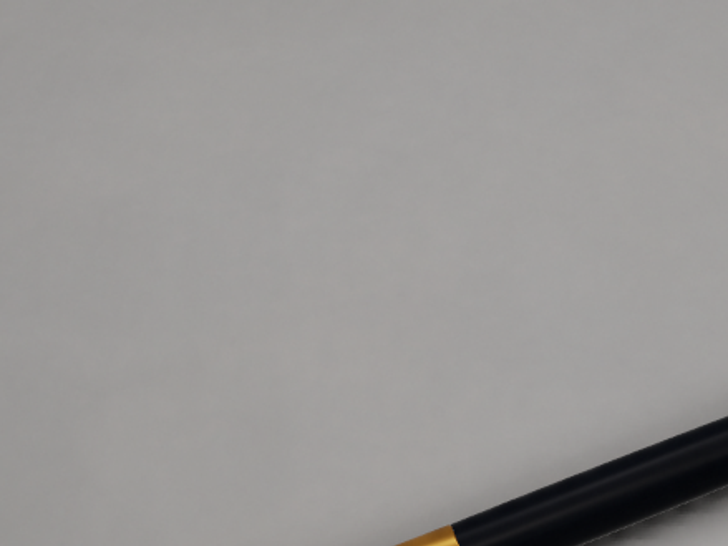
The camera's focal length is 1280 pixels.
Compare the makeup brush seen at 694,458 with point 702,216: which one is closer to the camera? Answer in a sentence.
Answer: Pretty sure it's the makeup brush seen at 694,458.
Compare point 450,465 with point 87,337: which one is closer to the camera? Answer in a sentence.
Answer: Pretty sure it's point 450,465.
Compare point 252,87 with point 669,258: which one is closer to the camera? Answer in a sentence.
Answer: Pretty sure it's point 669,258.
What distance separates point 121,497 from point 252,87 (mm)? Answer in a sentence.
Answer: I get 66 millimetres.
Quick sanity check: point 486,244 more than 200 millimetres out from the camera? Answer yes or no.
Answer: no
